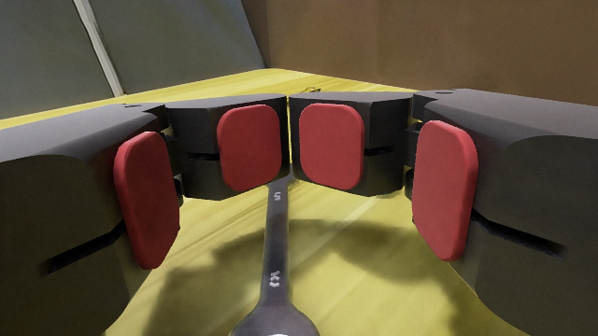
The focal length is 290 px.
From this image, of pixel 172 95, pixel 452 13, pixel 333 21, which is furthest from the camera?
pixel 333 21

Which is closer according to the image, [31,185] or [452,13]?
[31,185]

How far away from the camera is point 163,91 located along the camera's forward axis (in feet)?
1.591

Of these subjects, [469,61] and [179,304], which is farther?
[469,61]

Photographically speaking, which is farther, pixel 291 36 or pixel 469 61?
pixel 291 36

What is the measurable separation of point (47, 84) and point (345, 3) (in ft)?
1.499

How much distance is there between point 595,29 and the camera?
29.6 cm

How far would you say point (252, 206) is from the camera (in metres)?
0.186

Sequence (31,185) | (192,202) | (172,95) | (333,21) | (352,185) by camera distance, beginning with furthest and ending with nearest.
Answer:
(333,21) > (172,95) > (192,202) > (352,185) > (31,185)

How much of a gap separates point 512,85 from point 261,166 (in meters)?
0.380

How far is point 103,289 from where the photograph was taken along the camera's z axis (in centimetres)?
6.2

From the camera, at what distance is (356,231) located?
162 mm

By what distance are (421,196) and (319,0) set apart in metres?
0.525

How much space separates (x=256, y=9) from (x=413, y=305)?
62.1cm

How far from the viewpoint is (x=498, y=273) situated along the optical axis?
0.199 feet

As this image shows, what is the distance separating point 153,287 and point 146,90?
0.448m

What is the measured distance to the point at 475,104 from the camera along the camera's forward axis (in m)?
0.080

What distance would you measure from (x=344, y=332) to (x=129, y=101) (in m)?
0.450

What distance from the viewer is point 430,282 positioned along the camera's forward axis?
13.0 cm

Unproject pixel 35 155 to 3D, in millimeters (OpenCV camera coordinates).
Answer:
(-45, -2, 49)

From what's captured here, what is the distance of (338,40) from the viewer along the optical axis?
1.688 ft

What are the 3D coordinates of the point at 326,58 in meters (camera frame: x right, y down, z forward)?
(0.052, -0.205, 0.547)

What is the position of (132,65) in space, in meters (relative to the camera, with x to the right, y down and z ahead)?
(-0.267, -0.164, 0.468)
